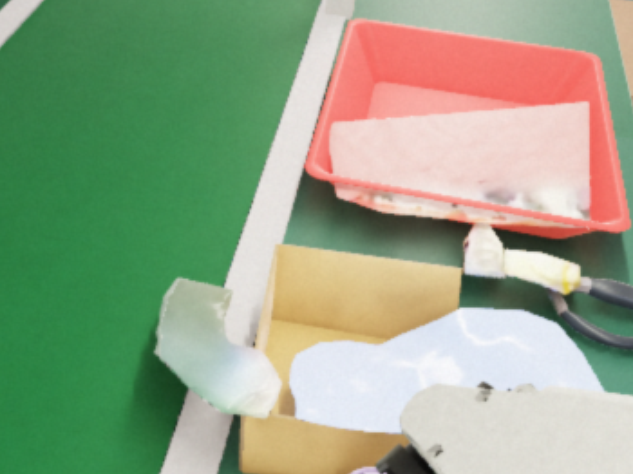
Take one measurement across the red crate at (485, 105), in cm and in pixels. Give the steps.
True span ≈ 33.4 cm
Opposite edges: (322, 107), (616, 152)
Apparent span = √((616 − 322)² + (152 − 107)²) = 297 px
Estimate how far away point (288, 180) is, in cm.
125.7
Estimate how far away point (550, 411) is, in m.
0.41
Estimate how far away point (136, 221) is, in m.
1.17
